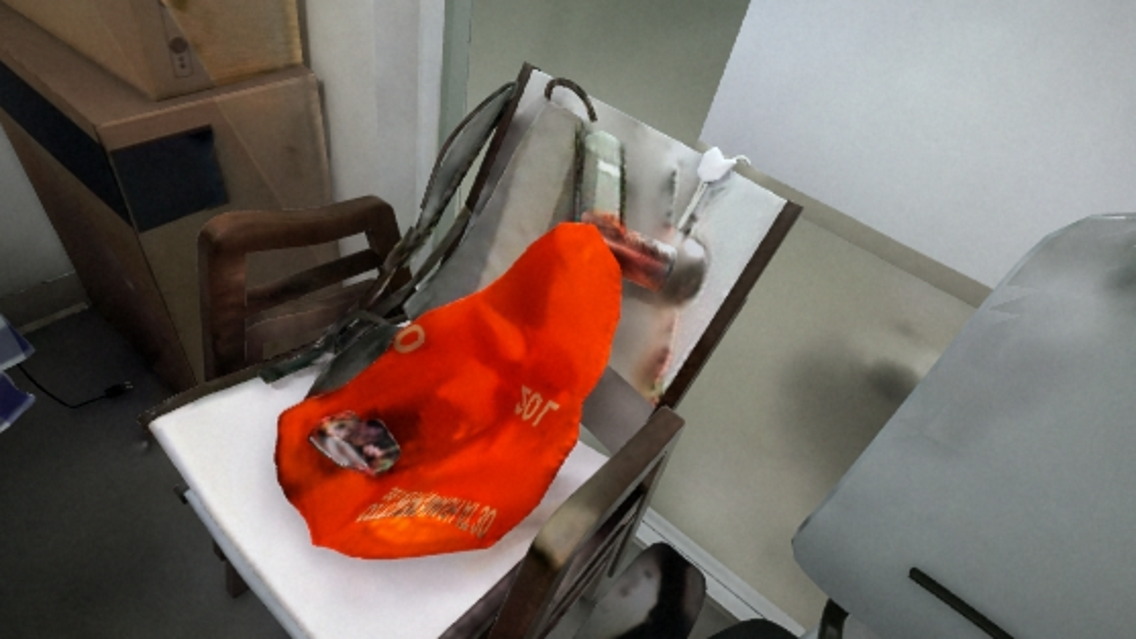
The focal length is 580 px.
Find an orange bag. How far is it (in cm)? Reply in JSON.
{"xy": [494, 425], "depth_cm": 71.7}
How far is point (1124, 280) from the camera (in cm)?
52.3
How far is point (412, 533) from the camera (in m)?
0.60
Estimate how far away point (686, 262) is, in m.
0.79
